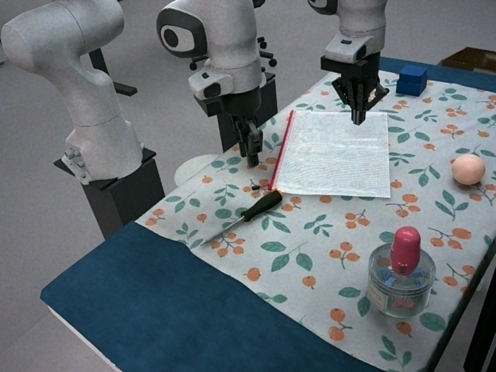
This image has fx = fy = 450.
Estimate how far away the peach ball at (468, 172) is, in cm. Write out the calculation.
Real size ~ 5.9 cm
Opposite edges: (468, 154), (468, 184)
Size in the image = 184 - 154 = 30 px
Depth = focal length * real size / size in the image = 450 * 5.9 / 30 = 88.5 cm
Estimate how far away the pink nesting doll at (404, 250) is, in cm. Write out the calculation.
Real size ~ 4.1 cm
Opposite edges: (390, 250), (420, 251)
Size in the image = sqrt((420 - 390)**2 + (251 - 250)**2) = 30 px
Depth = focal length * real size / size in the image = 450 * 4.1 / 30 = 61.5 cm
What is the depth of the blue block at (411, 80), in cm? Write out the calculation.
Real size ~ 8.2 cm
Opposite edges: (409, 95), (414, 65)
Size in the image = sqrt((414 - 409)**2 + (95 - 65)**2) = 30 px
Depth = focal length * real size / size in the image = 450 * 8.2 / 30 = 123.0 cm
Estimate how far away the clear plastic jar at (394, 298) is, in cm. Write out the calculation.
Real size ~ 8.6 cm
Opposite edges: (368, 293), (426, 304)
Size in the image = sqrt((426 - 368)**2 + (304 - 293)**2) = 59 px
Depth = focal length * real size / size in the image = 450 * 8.6 / 59 = 65.6 cm
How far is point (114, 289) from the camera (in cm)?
80.3
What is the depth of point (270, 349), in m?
0.675
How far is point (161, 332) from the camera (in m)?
0.720
